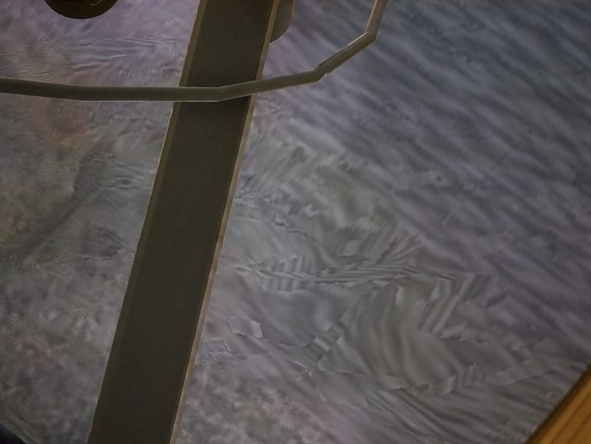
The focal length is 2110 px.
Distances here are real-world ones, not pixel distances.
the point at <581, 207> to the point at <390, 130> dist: 0.17 m.
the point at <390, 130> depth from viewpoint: 1.75 m.
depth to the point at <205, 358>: 1.66 m.
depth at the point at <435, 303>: 1.69 m.
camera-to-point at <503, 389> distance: 1.66 m.
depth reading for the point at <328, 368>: 1.66 m.
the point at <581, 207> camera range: 1.73 m.
